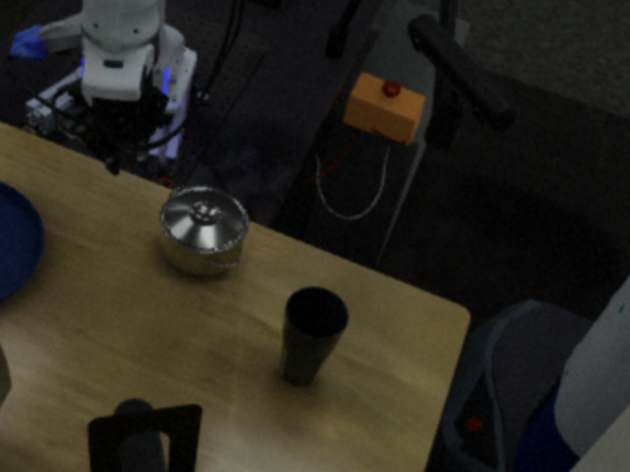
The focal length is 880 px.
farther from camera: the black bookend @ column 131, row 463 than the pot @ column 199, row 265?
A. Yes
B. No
B

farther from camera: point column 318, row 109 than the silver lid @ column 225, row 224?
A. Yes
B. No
A

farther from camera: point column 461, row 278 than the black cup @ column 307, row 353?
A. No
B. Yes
B

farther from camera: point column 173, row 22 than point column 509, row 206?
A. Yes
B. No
B

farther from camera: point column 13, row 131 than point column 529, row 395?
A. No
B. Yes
A

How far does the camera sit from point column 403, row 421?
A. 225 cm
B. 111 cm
B

